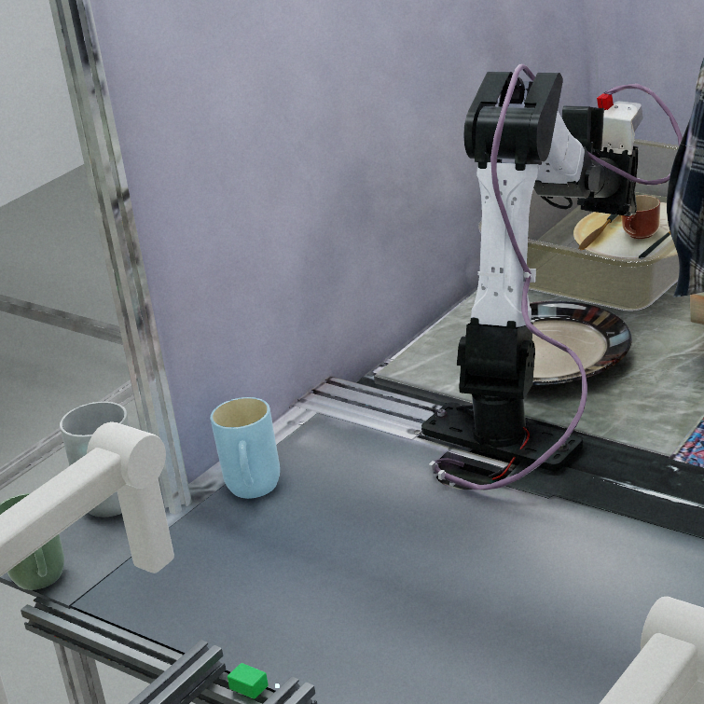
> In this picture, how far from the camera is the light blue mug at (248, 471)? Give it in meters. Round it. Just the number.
1.8
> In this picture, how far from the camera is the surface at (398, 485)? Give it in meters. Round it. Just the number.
1.9
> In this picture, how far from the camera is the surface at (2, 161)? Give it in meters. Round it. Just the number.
3.0
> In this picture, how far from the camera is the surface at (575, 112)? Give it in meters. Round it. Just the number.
2.1
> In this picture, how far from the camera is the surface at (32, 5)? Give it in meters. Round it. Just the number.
3.0
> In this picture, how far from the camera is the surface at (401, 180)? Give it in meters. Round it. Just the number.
2.2
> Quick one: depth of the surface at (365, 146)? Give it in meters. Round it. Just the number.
2.1
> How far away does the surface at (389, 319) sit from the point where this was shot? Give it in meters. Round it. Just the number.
2.2
